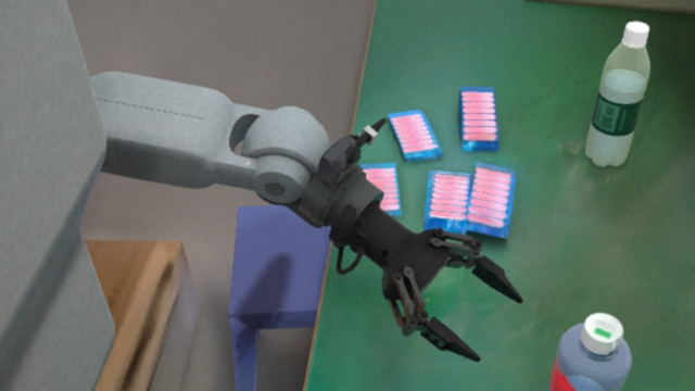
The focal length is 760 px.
What's the range from the camera to the clear bottle @ [628, 72]? (Unit: inches) Roughly is fine. Write numbers in words. Forty-one inches.
Is the clear bottle @ [628, 72]'s width bigger than 2 inches? Return a boolean. True
